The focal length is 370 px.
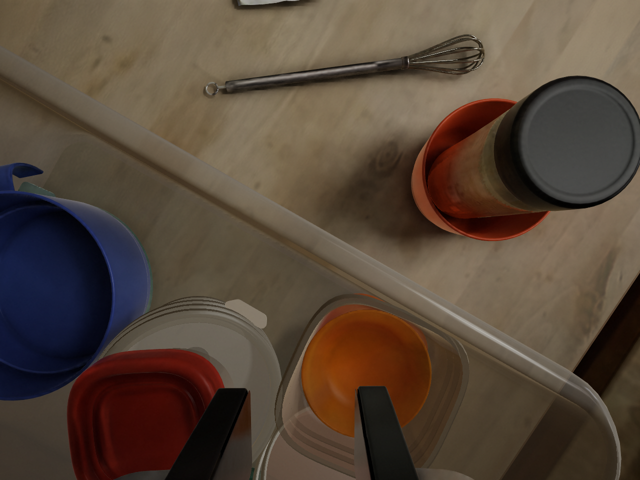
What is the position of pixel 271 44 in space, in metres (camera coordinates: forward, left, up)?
(0.241, 0.032, 0.129)

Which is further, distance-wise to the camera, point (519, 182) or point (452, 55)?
point (452, 55)

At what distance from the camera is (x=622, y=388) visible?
298mm

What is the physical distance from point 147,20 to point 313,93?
0.394 feet

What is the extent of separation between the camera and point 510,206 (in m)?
0.160

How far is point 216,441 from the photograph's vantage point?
0.067 m

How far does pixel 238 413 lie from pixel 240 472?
0.015 meters

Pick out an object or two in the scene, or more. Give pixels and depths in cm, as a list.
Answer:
- metal whisk [401, 62]: 23.0 cm

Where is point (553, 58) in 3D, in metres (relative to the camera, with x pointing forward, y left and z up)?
(0.241, -0.154, 0.119)

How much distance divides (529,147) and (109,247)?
19.9 centimetres

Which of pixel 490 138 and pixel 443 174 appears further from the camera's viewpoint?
pixel 443 174

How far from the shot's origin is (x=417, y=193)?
0.705ft

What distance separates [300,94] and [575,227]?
0.203 m

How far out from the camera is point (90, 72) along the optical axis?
242mm

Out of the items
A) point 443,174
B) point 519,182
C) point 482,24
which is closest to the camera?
point 519,182

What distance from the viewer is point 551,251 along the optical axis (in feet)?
0.798

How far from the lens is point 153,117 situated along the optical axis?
0.243 m

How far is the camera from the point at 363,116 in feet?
0.794
